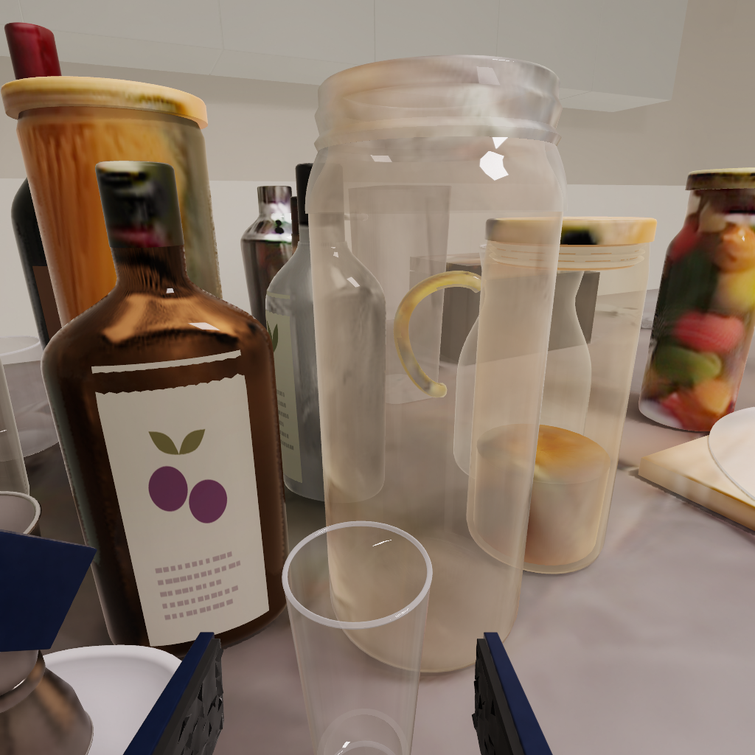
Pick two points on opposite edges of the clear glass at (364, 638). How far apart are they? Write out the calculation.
Physical size ≈ 4.0 cm
Edge pixels: (292, 638), (424, 638)
Size in pixels = 424 − 292 = 132 px
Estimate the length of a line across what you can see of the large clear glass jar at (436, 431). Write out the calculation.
Physical size ≈ 24.8 cm
Edge pixels: (436, 55), (436, 672)
Size in pixels = 672 − 55 = 617 px
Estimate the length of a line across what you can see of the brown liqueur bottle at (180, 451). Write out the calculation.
Physical size ≈ 19.2 cm
Edge pixels: (128, 247), (230, 643)
Size in pixels = √((230 − 128)² + (643 − 247)²) = 409 px
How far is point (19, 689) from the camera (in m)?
0.143
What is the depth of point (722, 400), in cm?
46.1
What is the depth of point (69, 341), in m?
0.190
